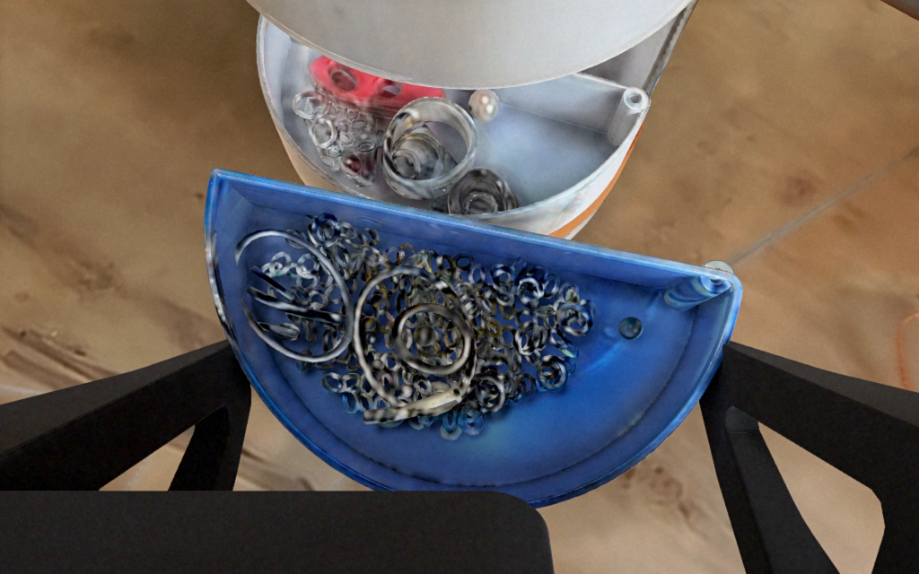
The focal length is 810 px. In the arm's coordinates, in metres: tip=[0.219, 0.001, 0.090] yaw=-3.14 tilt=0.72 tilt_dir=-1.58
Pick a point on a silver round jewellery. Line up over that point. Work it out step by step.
Silver round jewellery: at (260, 297)
Going straight down, the gripper lands at: (474, 374)
Gap right in the picture ≈ -0.043 m
Gap up in the picture ≈ 0.014 m
Picture right, in the arm's axes = (cos(yaw), sin(yaw)) = (cos(-3.14), sin(-3.14)) = (-1.000, -0.002)
Picture up, in the arm's axes = (-sin(yaw), cos(yaw)) = (0.002, -1.000)
Move = gap right × picture right + gap up × picture up = -0.043 × (-1.000, -0.002) + 0.014 × (0.002, -1.000) = (0.043, -0.014) m
Goal = tip + move = (0.219, 0.001) + (0.043, -0.014) = (0.262, -0.013) m
Distance to move = √(0.043² + (-0.014)²) = 0.045 m
Lined up before the move (within 0.02 m)? 0.045 ≥ 0.02, so no
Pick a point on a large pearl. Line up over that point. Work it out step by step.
Large pearl: at (480, 108)
Going straight down, the gripper lands at: (474, 374)
Gap right in the picture ≈ 0.002 m
Gap up in the picture ≈ 0.074 m
Picture right, in the arm's axes = (cos(yaw), sin(yaw)) = (cos(-3.14), sin(-3.14)) = (-1.000, -0.002)
Picture up, in the arm's axes = (-sin(yaw), cos(yaw)) = (0.002, -1.000)
Move = gap right × picture right + gap up × picture up = 0.002 × (-1.000, -0.002) + 0.074 × (0.002, -1.000) = (-0.002, -0.074) m
Goal = tip + move = (0.219, 0.001) + (-0.002, -0.074) = (0.217, -0.073) m
Distance to move = √((-0.002)² + (-0.074)²) = 0.074 m
Lined up before the move (within 0.02 m)? 0.074 ≥ 0.02, so no
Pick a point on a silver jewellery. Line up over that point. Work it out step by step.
Silver jewellery: at (459, 317)
Going straight down, the gripper lands at: (474, 374)
Gap right in the picture ≈ -0.003 m
Gap up in the picture ≈ 0.009 m
Picture right, in the arm's axes = (cos(yaw), sin(yaw)) = (cos(-3.14), sin(-3.14)) = (-1.000, -0.002)
Picture up, in the arm's axes = (-sin(yaw), cos(yaw)) = (0.002, -1.000)
Move = gap right × picture right + gap up × picture up = -0.003 × (-1.000, -0.002) + 0.009 × (0.002, -1.000) = (0.003, -0.009) m
Goal = tip + move = (0.219, 0.001) + (0.003, -0.009) = (0.222, -0.008) m
Distance to move = √(0.003² + (-0.009)²) = 0.009 m
Lined up before the move (within 0.02 m)? 0.009 < 0.02, so yes
